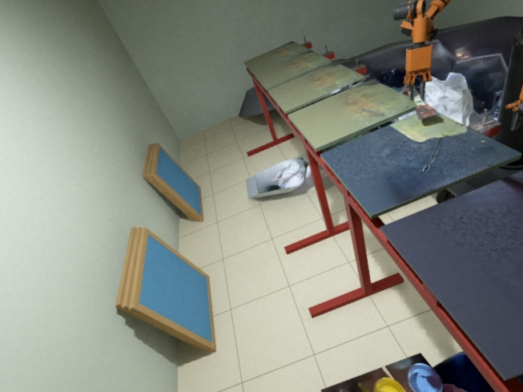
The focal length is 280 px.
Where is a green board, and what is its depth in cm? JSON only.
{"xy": [338, 123], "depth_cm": 133.5}
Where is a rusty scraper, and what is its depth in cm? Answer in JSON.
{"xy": [428, 111], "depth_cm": 109.2}
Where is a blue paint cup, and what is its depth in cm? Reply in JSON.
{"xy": [429, 386], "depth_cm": 97.5}
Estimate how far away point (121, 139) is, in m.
2.094
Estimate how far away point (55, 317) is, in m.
0.980
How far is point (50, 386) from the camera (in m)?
0.869
